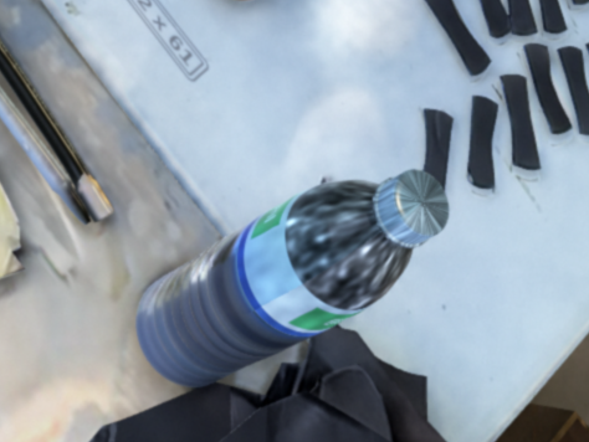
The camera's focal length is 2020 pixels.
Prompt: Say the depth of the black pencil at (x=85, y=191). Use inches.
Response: 39.8 inches from the camera.

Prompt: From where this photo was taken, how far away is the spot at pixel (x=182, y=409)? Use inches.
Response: Its depth is about 39.7 inches.

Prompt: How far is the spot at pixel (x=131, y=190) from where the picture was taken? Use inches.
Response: Estimated at 40.8 inches.

